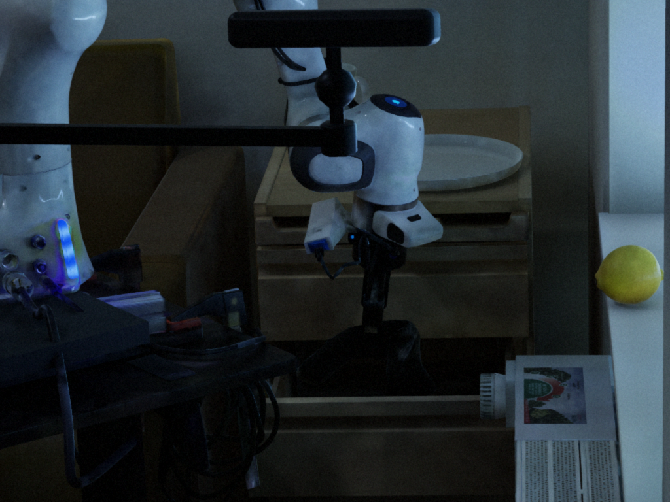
camera-to-pixel (467, 133) distance ... 3.79 m
the black sock at (399, 337)/the yellow lemon at (640, 267) farther from lens ... The black sock
the white plate at (463, 155) camera depth ... 3.64 m
